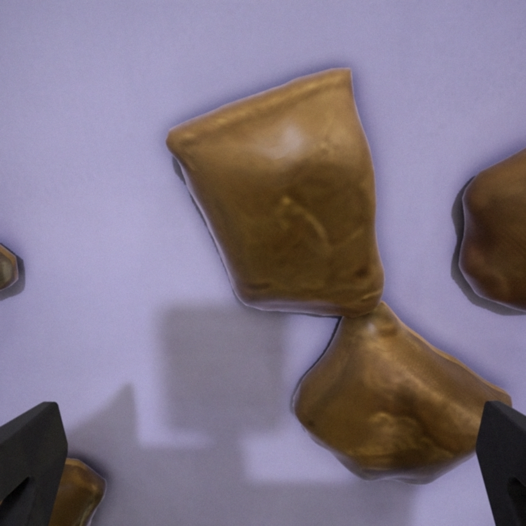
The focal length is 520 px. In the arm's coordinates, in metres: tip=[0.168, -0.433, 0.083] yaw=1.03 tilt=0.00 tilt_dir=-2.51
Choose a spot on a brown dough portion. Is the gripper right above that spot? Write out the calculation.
Brown dough portion: at (371, 398)
Going straight down, the gripper lands at: (271, 298)
Error right in the image: about 0.033 m
Error up in the image: about -0.037 m
Image right, in the arm's axes = (cos(yaw), sin(yaw)) = (cos(1.03), sin(1.03)) = (0.515, 0.857)
Image up, in the arm's axes = (-sin(yaw), cos(yaw)) = (-0.857, 0.515)
Move = error right * image right + error up * image up = 0.033 * (0.515, 0.857) + (-0.037) * (-0.857, 0.515) = (0.049, 0.009) m
New position = tip + move = (0.168, -0.433) + (0.049, 0.009) = (0.217, -0.424) m
Length of the move = sqrt(0.049^2 + 0.009^2) = 0.050 m
Lined up (within 0.02 m)? 0.050 >= 0.02, so no
